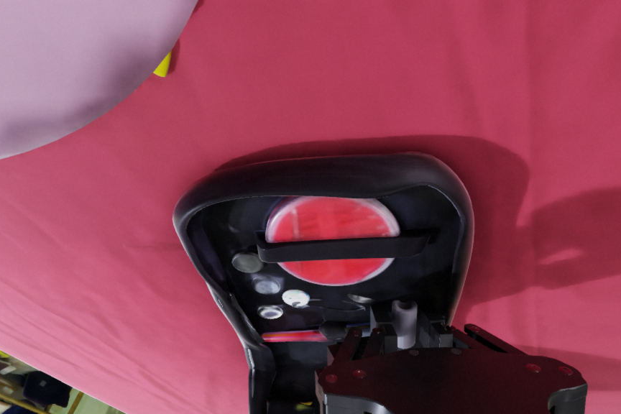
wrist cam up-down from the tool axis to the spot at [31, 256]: up: 3 cm
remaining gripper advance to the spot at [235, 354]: 6 cm
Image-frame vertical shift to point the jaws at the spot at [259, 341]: down
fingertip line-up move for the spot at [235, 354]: left: 10 cm / down: 5 cm
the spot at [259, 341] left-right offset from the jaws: left: 8 cm
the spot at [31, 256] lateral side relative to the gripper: left
